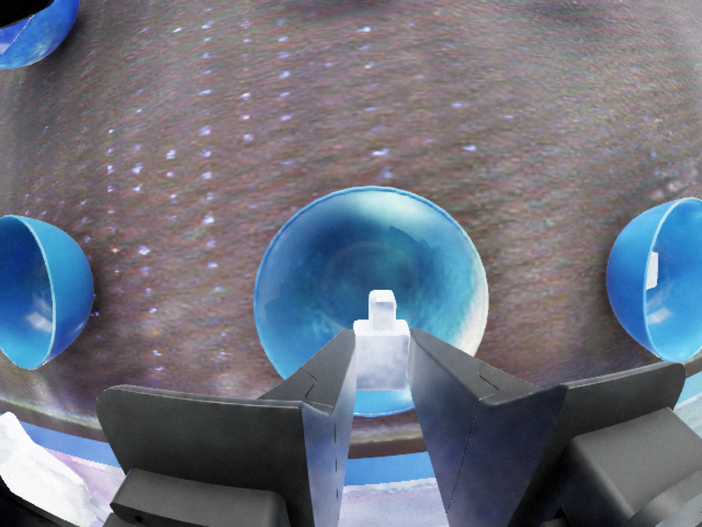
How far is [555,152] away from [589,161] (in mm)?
25

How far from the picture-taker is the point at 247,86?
171 mm

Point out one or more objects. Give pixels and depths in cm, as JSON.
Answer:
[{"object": "small white block", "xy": [385, 342], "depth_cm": 10.1}, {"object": "crumpled white sheet", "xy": [11, 430], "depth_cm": 15.3}]

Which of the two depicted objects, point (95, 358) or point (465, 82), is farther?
point (95, 358)

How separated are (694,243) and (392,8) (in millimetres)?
233

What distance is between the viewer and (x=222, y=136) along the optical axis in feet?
0.57

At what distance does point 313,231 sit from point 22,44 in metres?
0.23

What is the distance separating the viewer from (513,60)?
0.538ft

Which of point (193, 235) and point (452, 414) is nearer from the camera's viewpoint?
point (452, 414)

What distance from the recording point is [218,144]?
0.571ft

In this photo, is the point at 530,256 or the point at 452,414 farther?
the point at 530,256

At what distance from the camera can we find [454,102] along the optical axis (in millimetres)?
168

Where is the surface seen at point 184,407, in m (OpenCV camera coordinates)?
(-0.019, 0.016, 0.034)

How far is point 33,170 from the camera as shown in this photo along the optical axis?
0.586 ft

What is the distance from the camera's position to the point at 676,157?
16.3cm

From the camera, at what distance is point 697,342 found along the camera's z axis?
0.417ft

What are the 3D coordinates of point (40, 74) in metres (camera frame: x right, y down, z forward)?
(-0.253, -0.154, 0.173)

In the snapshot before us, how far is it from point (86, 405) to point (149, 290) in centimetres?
11.9
